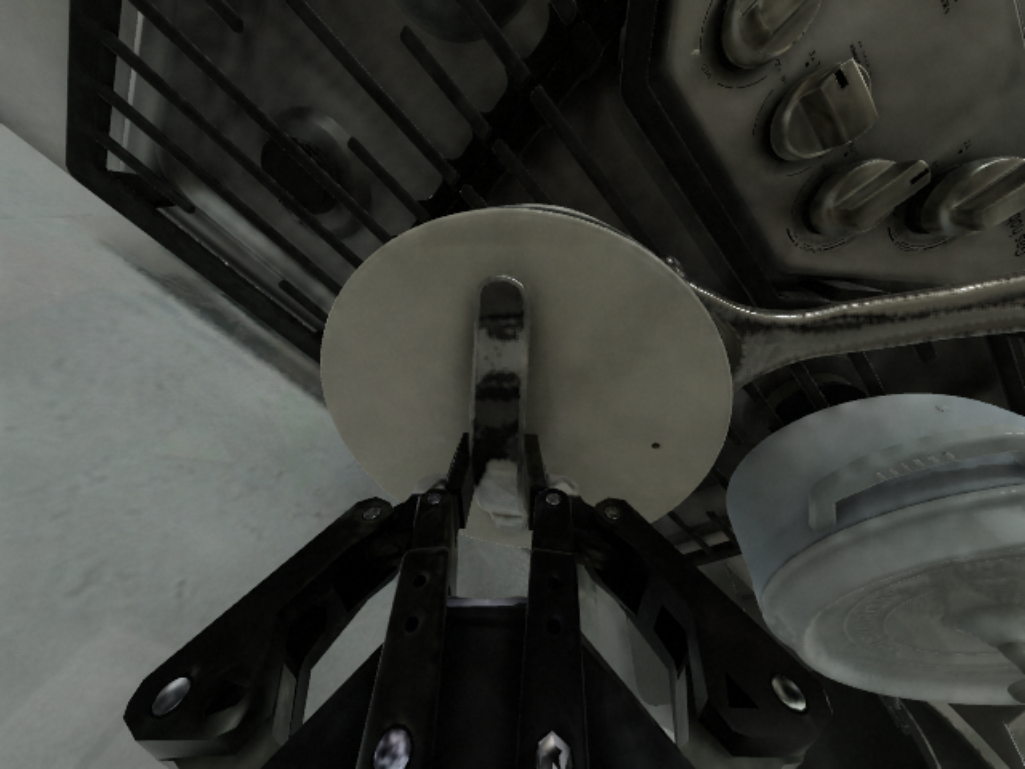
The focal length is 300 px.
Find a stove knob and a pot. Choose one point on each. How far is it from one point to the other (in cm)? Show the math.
Stove knob: pixel (872, 201), depth ≈ 18.1 cm
Pot: pixel (875, 438), depth ≈ 21.1 cm
Gap in the image plane ≈ 15.2 cm
Depth gap = 21.1 − 18.1 = 3.0 cm
Total distance = √(gap in the image plane² + depth gap²) = √(15.2² + 3.0²) = 15.5 cm
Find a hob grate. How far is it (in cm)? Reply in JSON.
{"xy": [100, 34], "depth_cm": 19.7}
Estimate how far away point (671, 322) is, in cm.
11.4
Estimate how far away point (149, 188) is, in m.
0.273
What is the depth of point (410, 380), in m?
0.145
